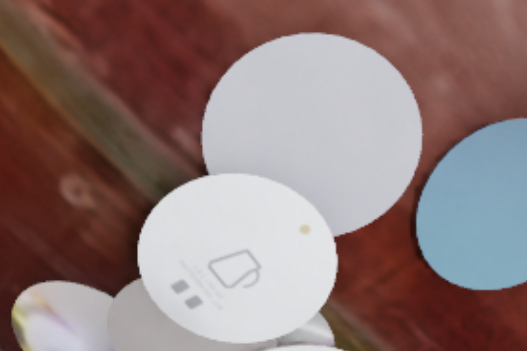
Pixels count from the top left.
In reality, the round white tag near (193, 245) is 5 centimetres wide.
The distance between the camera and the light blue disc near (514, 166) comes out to 12 centimetres.
